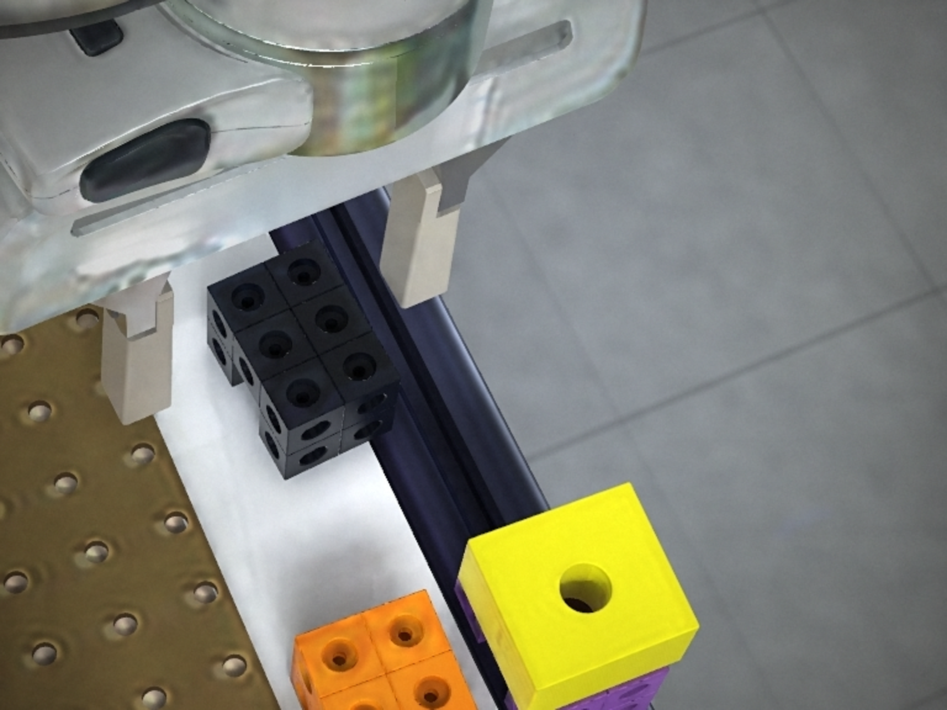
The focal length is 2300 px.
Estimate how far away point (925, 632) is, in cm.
180.6
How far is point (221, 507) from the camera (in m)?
0.729
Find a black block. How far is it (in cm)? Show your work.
Position in the image: (291, 296)
Edge pixels: (251, 266), (353, 448)
Size in pixels = √((353 - 251)² + (448 - 266)²) = 209 px
Physical size ≈ 6.7 cm
Distance from the camera = focal length × physical size / size in pixels = 2300 × 6.7 / 209 = 73.7 cm
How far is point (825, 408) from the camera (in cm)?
188.3
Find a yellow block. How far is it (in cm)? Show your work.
Position in the image: (540, 562)
Edge pixels: (484, 635), (669, 562)
Size in pixels = √((669 - 484)² + (635 - 562)²) = 199 px
Physical size ≈ 5.9 cm
Distance from the camera = focal length × physical size / size in pixels = 2300 × 5.9 / 199 = 68.2 cm
